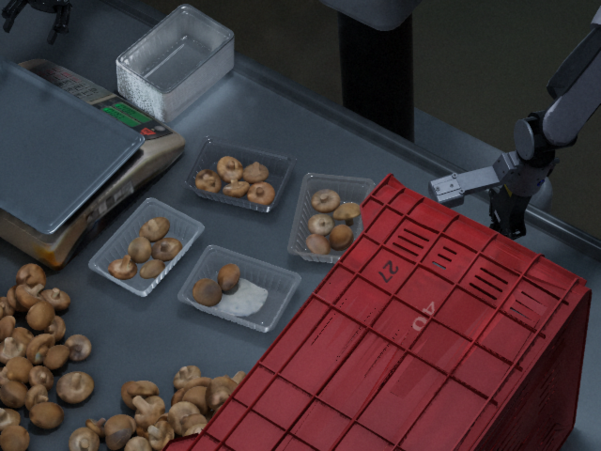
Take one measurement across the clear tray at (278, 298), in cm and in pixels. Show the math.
Actual size ≈ 16.7 cm
Edges: (191, 271), (287, 305)
Apparent size = √((287 - 191)² + (305 - 271)²) = 102 px
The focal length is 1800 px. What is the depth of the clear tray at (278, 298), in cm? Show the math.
Distance from the camera = focal length · actual size / apparent size = 1800 · 16.7 / 102 = 294.7 cm
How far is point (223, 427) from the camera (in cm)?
225.8
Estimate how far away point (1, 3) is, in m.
3.290
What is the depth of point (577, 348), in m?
2.473
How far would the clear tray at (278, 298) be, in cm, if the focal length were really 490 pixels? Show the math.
Distance from the camera = focal length · actual size / apparent size = 490 · 16.7 / 102 = 80.2 cm
